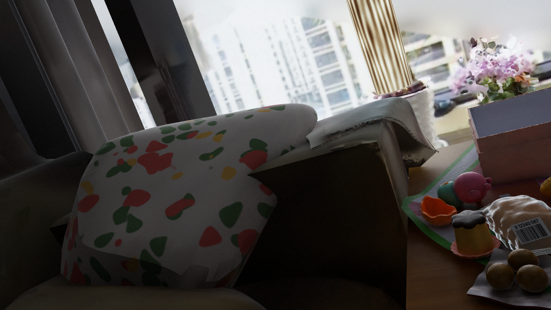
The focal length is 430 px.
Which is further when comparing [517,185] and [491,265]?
[517,185]

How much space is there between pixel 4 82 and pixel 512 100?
48.85 inches

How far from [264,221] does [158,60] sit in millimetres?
614

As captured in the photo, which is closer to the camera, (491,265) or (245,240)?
(491,265)

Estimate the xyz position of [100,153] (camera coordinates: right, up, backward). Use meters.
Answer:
(-0.282, 0.002, -0.690)

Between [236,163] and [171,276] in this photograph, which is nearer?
[171,276]

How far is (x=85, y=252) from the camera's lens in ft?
1.90

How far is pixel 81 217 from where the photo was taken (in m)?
0.61

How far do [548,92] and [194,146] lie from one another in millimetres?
559

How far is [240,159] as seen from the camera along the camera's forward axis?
2.016 feet

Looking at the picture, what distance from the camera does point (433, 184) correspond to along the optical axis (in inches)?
24.91

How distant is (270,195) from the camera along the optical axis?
584 mm

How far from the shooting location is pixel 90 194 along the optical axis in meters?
0.63

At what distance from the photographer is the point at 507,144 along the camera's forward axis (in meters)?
0.54

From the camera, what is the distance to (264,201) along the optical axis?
57.9cm

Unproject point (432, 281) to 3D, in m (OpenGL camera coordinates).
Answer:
(0.156, -0.126, -0.425)

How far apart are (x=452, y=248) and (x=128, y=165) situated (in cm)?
47.0
